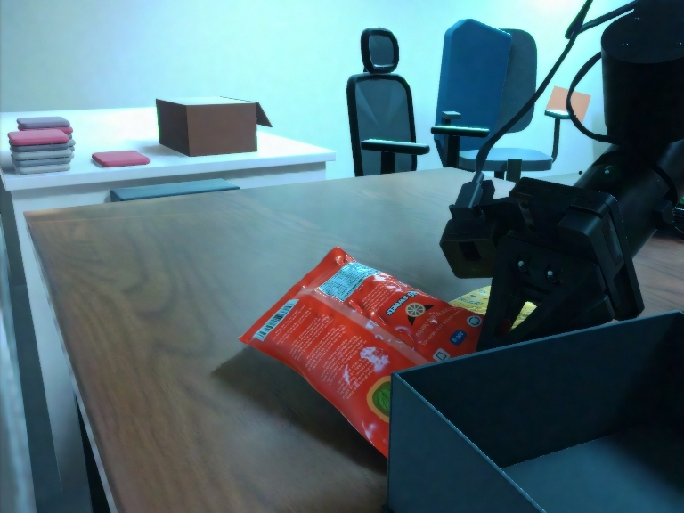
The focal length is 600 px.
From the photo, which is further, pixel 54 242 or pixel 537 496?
pixel 54 242

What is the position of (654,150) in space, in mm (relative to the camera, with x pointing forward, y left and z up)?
(373, -193, 65)

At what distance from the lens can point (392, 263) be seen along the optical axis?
2.256 ft

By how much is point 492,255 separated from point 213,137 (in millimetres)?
1118

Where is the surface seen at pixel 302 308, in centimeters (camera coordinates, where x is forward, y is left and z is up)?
(42.1, 2.8, -3.6)

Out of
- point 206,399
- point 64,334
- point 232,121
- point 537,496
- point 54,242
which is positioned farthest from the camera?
point 232,121

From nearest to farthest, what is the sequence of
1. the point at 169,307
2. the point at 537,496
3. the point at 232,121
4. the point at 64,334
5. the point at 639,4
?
1. the point at 537,496
2. the point at 639,4
3. the point at 64,334
4. the point at 169,307
5. the point at 232,121

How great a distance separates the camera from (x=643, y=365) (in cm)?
36.3

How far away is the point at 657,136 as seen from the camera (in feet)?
1.16

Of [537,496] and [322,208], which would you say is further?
[322,208]

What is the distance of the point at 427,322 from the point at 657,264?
1.422 ft

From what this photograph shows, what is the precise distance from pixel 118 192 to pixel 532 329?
3.500 feet

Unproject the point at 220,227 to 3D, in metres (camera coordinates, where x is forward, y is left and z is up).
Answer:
(0.828, 0.167, 0.040)

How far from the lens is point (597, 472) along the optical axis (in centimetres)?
33.5

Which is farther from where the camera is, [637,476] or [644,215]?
[644,215]

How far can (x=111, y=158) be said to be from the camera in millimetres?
1297

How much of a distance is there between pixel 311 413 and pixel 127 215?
1.946ft

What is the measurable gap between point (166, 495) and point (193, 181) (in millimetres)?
1095

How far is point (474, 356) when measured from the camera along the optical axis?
12.05 inches

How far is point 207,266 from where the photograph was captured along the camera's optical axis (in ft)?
2.21

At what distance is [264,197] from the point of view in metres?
1.01

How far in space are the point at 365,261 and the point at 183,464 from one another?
1.258 feet

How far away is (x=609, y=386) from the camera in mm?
356
